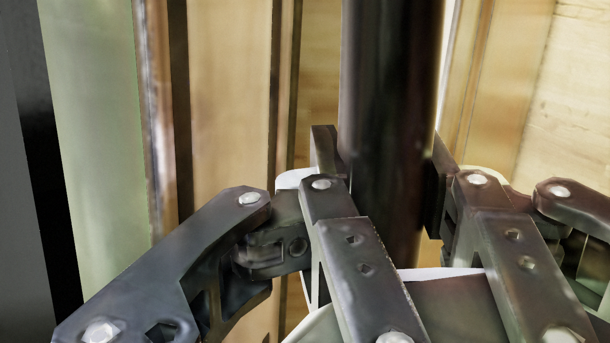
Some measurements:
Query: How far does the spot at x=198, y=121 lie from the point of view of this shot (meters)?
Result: 0.144 m
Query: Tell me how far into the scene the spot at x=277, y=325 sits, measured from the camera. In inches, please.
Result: 9.8 in
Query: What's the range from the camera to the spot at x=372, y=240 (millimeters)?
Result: 100 mm
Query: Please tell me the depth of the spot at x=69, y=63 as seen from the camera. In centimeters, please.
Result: 12.7 cm
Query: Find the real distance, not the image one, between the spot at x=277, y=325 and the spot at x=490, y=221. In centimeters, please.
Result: 16.5 cm
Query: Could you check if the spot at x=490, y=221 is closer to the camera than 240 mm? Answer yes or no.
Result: Yes
